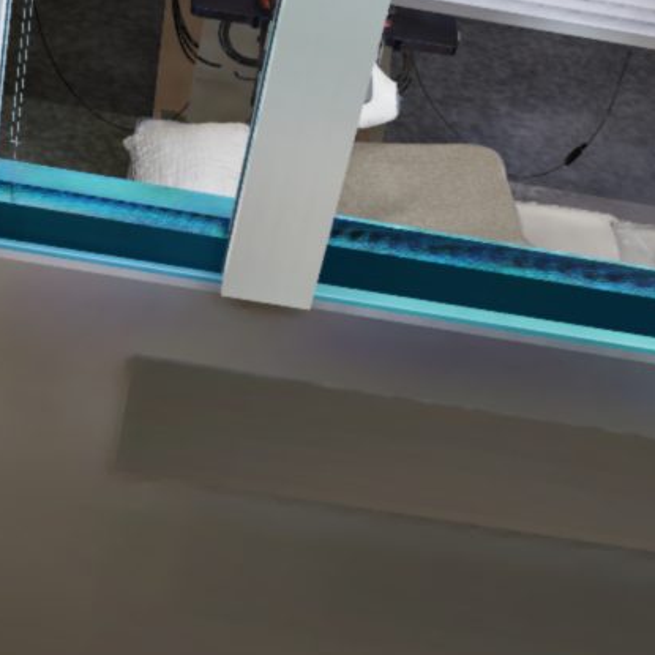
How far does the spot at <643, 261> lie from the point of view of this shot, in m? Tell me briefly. Approximately 4.06 meters.
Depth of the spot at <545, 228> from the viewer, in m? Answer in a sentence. The spot at <545, 228> sits about 4.06 meters away.
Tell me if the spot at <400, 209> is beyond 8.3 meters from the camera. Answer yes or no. no
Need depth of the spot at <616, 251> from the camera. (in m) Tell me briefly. Estimated at 4.08 meters.
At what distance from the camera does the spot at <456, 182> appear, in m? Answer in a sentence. The depth is 3.85 meters.
